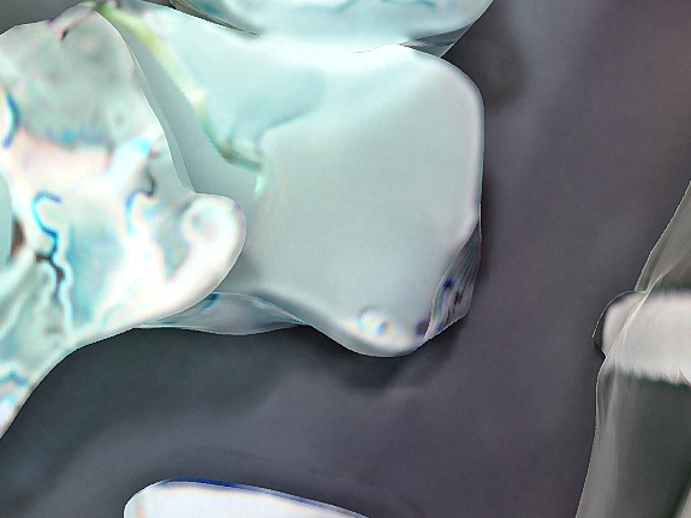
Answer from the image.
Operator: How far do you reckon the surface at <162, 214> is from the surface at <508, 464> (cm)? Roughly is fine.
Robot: About 9 centimetres
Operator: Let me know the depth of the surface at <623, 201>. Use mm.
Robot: About 196 millimetres
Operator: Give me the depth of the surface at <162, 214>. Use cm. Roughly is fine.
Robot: About 15 centimetres
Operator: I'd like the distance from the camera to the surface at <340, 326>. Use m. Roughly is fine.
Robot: About 0.17 metres
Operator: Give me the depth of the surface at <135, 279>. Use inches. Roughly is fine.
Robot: About 6 inches
